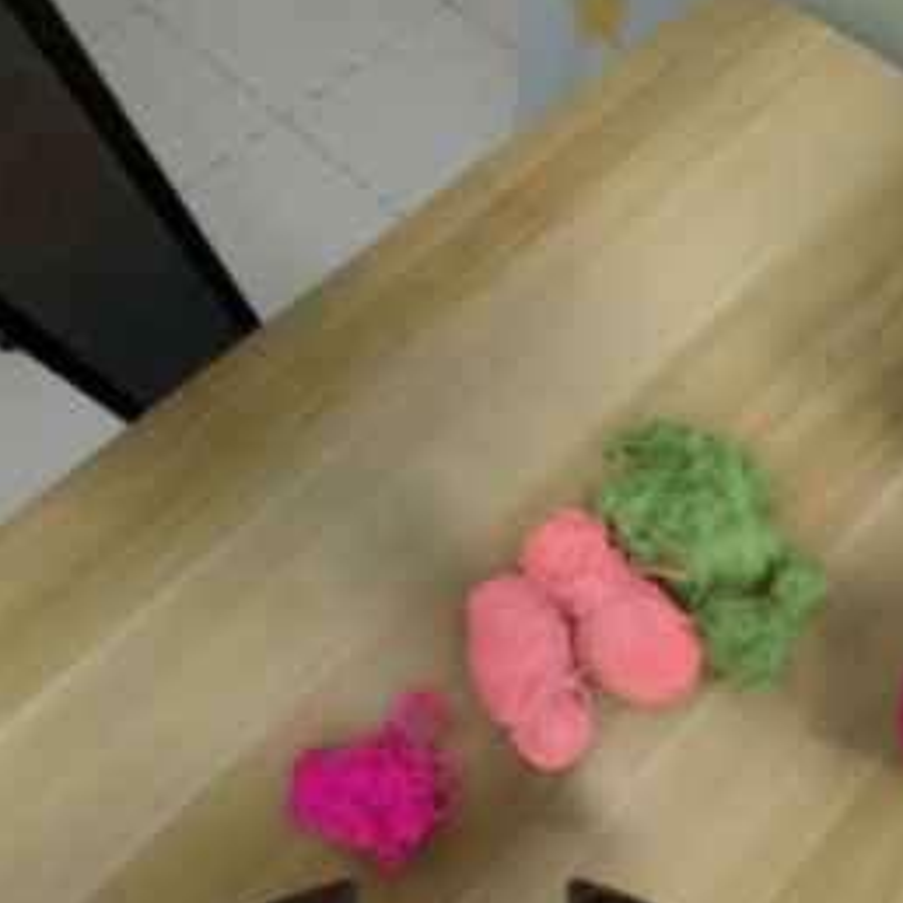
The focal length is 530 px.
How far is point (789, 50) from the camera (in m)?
0.389
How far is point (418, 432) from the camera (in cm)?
30.5
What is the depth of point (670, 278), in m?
0.334
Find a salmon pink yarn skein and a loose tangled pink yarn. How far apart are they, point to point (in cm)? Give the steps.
Salmon pink yarn skein: at (519, 635), depth ~ 23.1 cm
Loose tangled pink yarn: at (369, 806), depth ~ 22.7 cm
Offset across the image ~ 9.8 cm
Depth offset = 23.1 - 22.7 = 0.4 cm
Distance = sqrt(offset across the image**2 + depth offset**2) = sqrt(9.8**2 + 0.4**2) = 9.8 cm
